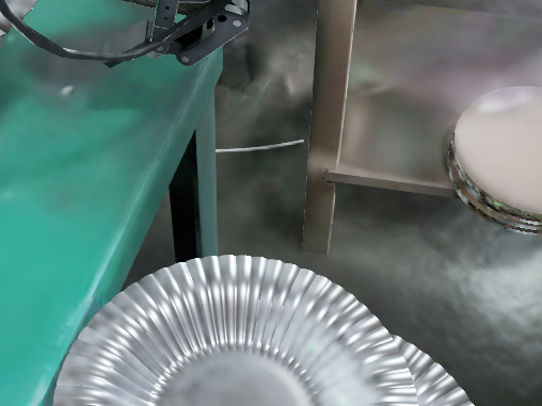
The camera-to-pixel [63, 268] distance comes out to 22.7 inches.
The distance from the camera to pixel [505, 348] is 54.0 inches.
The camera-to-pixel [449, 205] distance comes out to 60.3 inches.
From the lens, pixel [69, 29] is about 27.9 inches away.
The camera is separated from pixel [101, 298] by 23.2 inches.
